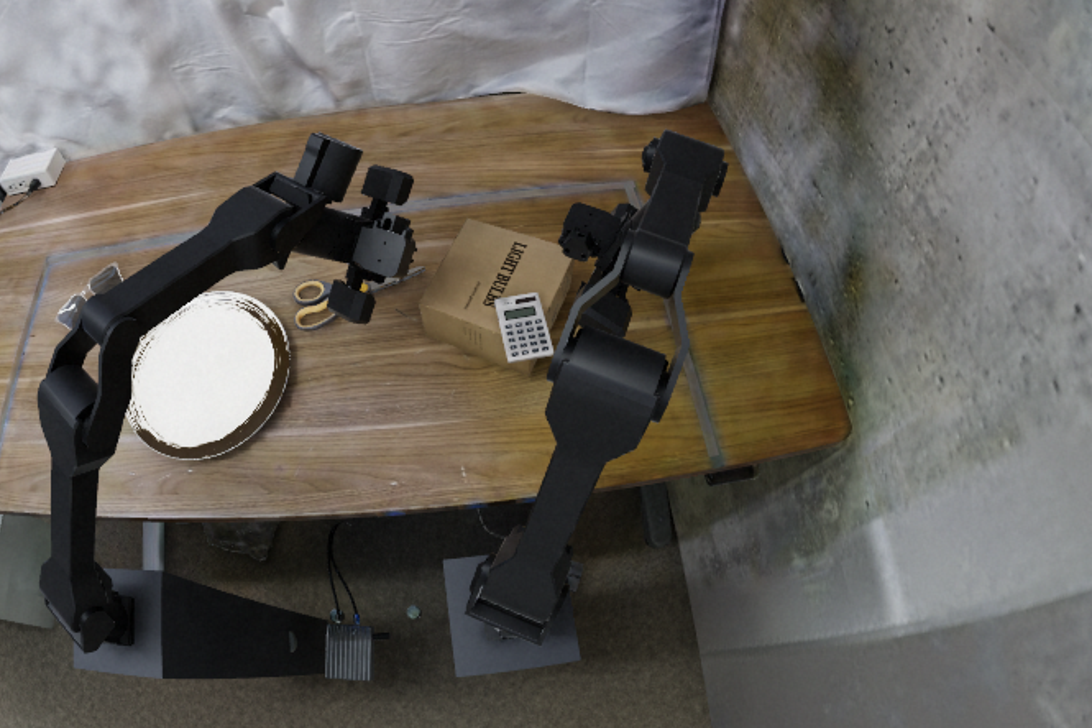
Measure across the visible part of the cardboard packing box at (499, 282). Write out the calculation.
Physical span ≈ 16.9 cm
Opposite edges: (471, 353), (519, 233)
Span in pixels = √((519 - 471)² + (353 - 233)²) = 129 px
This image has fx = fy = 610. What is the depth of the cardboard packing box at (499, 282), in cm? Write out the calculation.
Depth = focal length × physical span / span in pixels = 610 × 16.9 / 129 = 79.9 cm
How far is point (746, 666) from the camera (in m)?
1.038
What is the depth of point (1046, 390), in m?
0.394
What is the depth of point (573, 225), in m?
0.644
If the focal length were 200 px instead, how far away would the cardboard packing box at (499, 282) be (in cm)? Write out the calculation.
Depth = focal length × physical span / span in pixels = 200 × 16.9 / 129 = 26.2 cm
